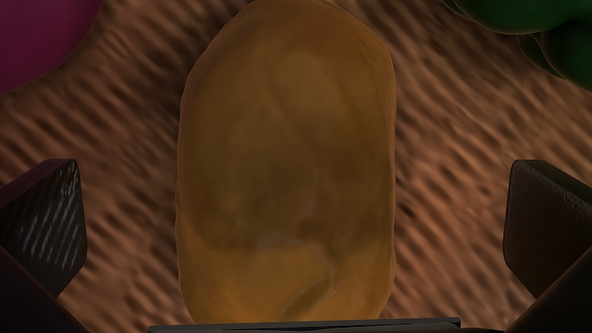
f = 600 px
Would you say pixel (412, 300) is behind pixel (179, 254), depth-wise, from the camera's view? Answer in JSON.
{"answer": true}
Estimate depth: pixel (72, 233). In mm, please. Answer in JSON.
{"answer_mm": 116}
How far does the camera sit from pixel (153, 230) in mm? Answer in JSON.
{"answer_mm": 172}
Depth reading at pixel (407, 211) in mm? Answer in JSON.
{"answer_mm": 173}
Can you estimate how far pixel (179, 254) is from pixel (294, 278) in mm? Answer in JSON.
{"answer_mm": 28}
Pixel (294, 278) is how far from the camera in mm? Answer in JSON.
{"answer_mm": 114}
